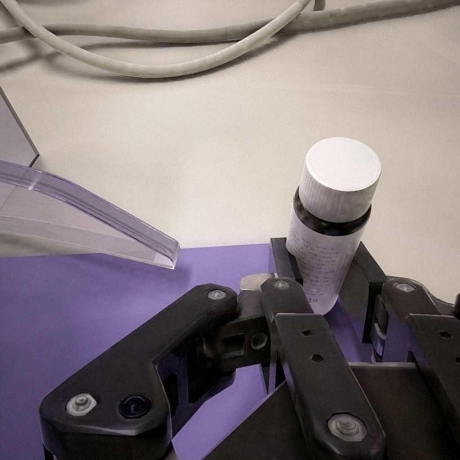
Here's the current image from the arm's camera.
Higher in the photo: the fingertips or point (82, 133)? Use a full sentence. Point (82, 133) is higher in the photo.
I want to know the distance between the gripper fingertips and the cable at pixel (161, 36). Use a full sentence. The gap between the jaw tips and the cable at pixel (161, 36) is about 20.1 centimeters.
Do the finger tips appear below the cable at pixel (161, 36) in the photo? Yes.
